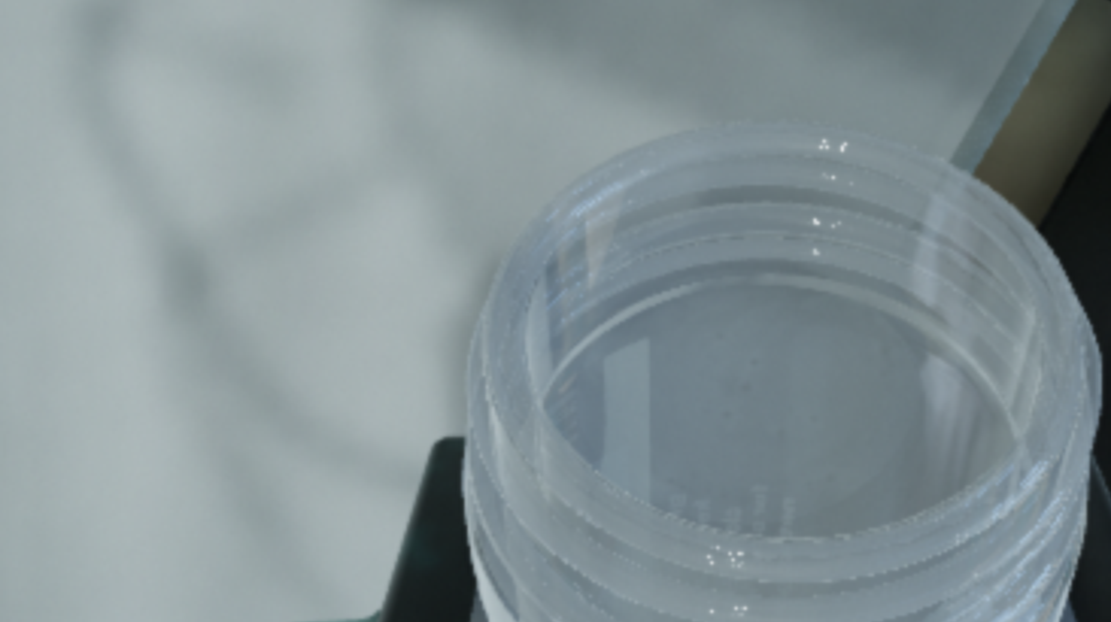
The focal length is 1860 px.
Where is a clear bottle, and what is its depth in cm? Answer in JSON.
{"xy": [854, 326], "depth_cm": 16.2}
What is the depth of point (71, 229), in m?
0.242
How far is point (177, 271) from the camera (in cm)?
24.6
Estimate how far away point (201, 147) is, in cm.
23.6
